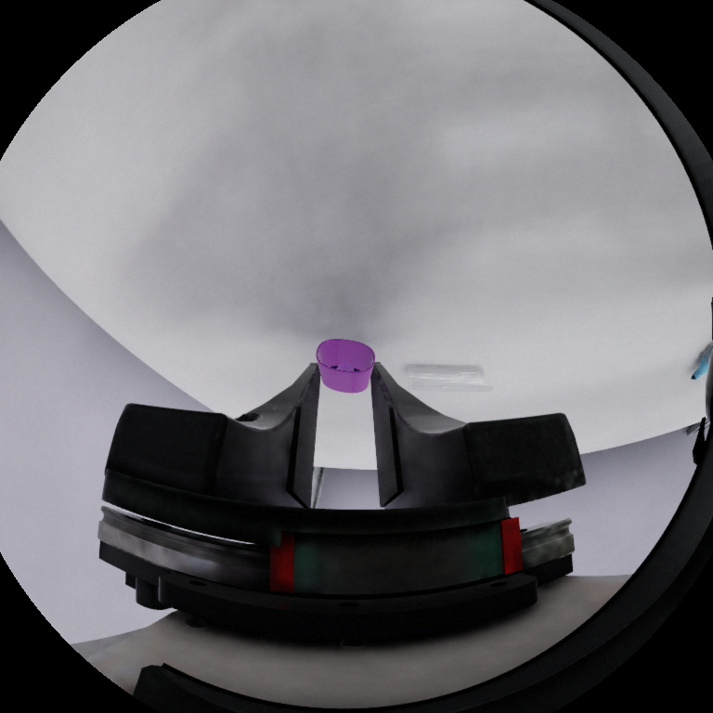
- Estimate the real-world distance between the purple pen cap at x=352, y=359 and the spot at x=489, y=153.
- about 11.4 cm
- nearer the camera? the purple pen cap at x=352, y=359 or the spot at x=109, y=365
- the purple pen cap at x=352, y=359
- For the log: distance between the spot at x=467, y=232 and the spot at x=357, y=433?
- about 24.1 cm
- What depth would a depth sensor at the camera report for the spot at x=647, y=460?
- about 25.2 cm
